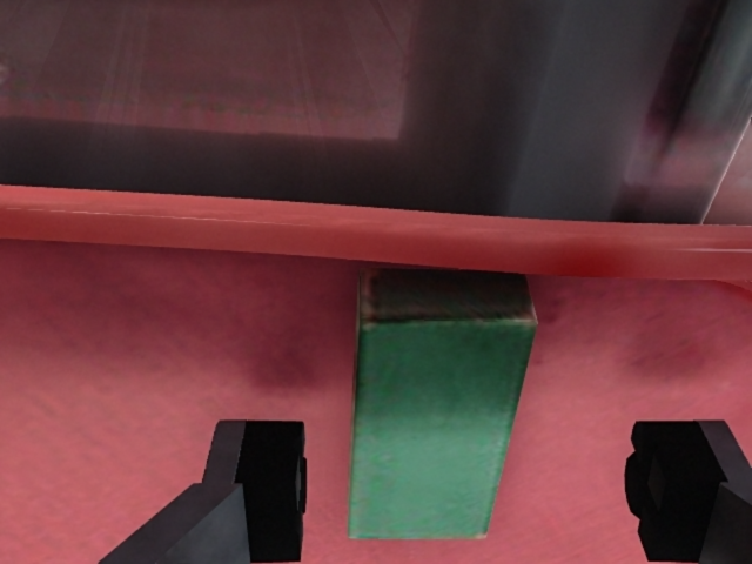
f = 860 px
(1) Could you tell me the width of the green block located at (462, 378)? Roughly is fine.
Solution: I'd say 3 cm.
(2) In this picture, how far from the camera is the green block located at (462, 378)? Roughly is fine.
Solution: 15 cm, roughly.
